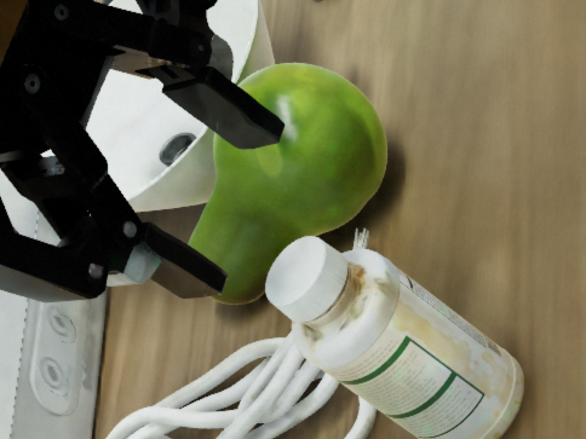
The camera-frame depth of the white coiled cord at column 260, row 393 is 1.179m.
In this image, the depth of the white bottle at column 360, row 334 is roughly 1.067m.
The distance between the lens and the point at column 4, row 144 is 0.982m.
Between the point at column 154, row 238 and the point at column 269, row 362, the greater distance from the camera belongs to the point at column 269, row 362.
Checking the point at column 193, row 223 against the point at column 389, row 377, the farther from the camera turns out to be the point at column 193, row 223.
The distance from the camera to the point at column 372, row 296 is 1.069m.
